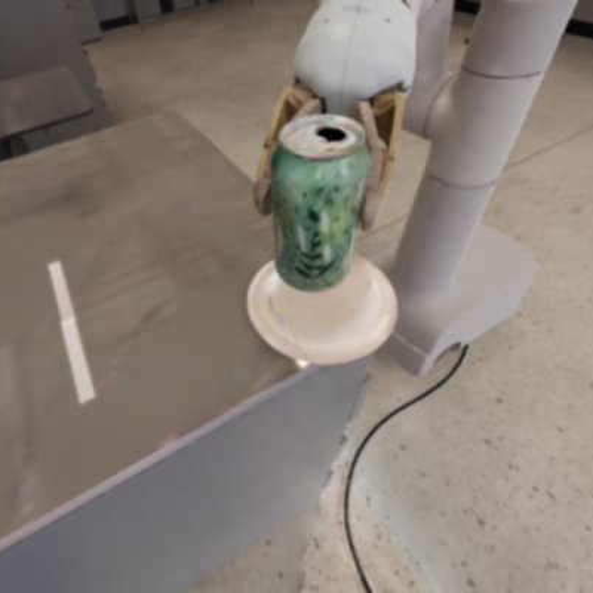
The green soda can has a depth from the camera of 20.9 cm.
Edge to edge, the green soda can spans 6.1 cm.
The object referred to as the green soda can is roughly 12.9 cm long.
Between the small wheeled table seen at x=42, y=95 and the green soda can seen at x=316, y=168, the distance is 165.7 cm.
